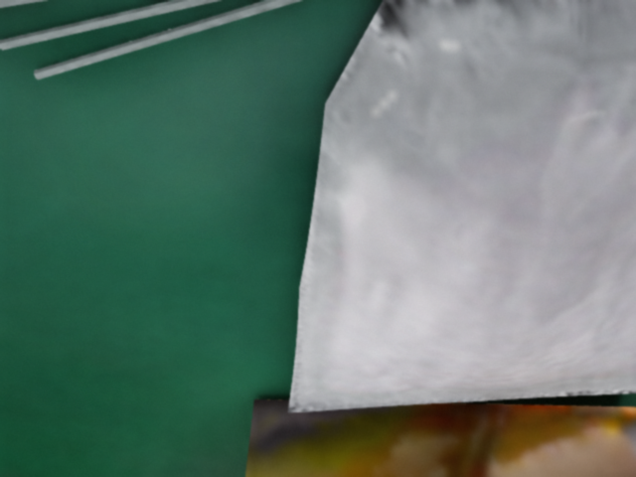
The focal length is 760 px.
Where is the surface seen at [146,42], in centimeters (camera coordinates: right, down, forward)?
(-3.9, -4.4, 17.1)

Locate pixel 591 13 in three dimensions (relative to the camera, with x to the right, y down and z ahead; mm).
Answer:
(55, -45, 151)

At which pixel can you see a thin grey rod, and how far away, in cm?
[181, 30], 16.9 cm

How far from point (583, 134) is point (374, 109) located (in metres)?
0.045

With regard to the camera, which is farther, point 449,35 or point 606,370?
point 606,370

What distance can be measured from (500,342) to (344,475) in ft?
0.282

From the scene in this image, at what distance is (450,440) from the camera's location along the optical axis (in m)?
0.268

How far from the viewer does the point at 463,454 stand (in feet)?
0.865

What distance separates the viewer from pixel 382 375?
0.254 meters

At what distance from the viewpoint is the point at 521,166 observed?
0.529ft

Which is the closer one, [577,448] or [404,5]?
[404,5]

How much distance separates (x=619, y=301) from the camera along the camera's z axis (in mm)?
209

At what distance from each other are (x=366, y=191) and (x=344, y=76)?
2.9 centimetres

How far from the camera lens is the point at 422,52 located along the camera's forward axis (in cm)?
15.8

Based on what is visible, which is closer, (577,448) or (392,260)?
(392,260)

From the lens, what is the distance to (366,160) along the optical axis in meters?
0.179

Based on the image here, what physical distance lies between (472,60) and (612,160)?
0.037 m

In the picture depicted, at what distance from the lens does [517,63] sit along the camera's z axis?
0.152 meters
